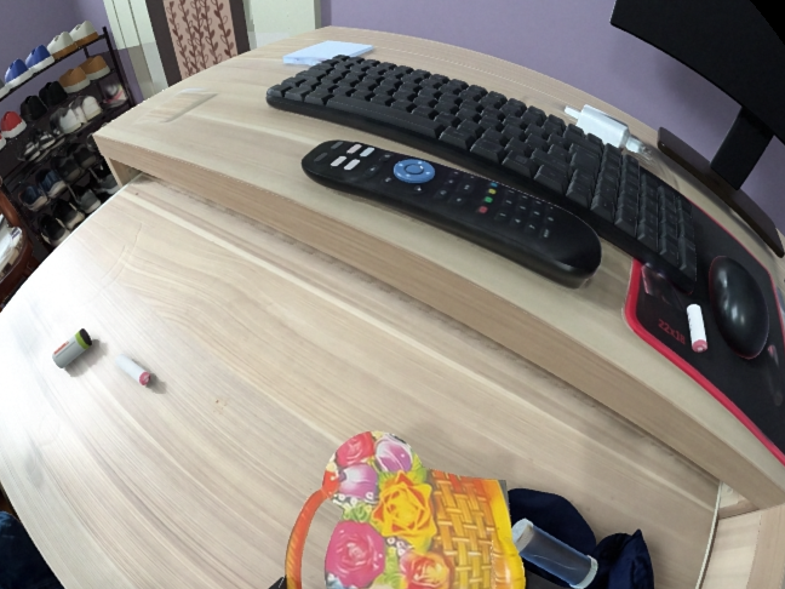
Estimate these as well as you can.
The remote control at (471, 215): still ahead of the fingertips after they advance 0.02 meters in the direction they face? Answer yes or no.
yes
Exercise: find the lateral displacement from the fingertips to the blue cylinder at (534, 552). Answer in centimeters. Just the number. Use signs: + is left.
-7.4
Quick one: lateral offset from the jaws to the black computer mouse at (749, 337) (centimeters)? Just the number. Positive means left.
-24.2
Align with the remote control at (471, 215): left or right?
right
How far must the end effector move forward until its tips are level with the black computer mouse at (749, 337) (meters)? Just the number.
0.006
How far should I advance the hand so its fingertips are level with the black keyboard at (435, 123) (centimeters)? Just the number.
8.6
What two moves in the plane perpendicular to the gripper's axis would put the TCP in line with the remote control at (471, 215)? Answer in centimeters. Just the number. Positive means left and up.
[-4.1, 15.9]
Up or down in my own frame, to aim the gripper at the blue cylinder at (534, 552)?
down
